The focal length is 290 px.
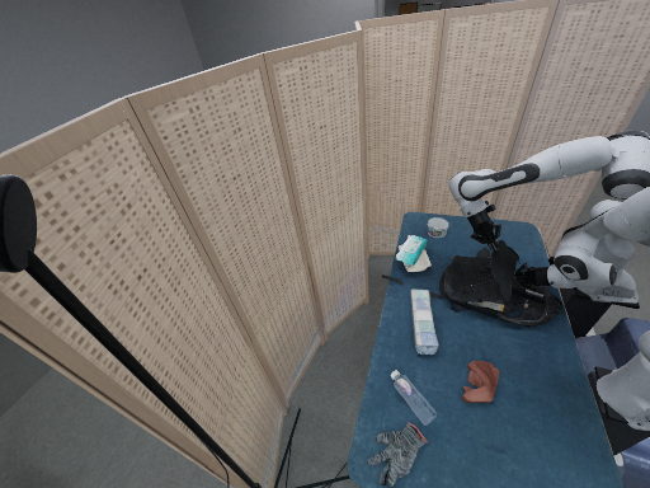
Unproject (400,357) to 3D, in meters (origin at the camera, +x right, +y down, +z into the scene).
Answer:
(0.291, 0.438, 1.118)

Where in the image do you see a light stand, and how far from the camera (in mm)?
(12,257), 300 mm

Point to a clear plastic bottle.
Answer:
[423,407]

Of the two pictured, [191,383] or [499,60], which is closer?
[191,383]

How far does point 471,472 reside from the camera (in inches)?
32.94

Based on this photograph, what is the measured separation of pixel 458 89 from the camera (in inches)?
64.81

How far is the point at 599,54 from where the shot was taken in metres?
1.378

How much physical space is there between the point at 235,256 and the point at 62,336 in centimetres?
58.7

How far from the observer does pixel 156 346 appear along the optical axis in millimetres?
663

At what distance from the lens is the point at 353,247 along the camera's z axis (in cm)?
177.7

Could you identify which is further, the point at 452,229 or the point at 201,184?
the point at 452,229

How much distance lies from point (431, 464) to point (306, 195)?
1.067 metres

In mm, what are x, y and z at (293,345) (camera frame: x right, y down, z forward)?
(-173, 561, 1612)

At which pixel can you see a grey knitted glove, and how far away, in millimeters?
(410, 441), 900 millimeters

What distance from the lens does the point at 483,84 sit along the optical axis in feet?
5.240

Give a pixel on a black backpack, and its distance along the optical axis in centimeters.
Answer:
[472, 277], 130.3 centimeters

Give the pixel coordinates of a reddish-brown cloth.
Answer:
(483, 378)

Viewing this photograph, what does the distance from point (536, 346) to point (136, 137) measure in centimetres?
143.4

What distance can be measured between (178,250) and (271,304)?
61.6cm

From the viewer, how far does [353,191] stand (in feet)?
5.071

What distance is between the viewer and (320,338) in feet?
6.418

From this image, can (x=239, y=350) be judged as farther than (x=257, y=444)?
No
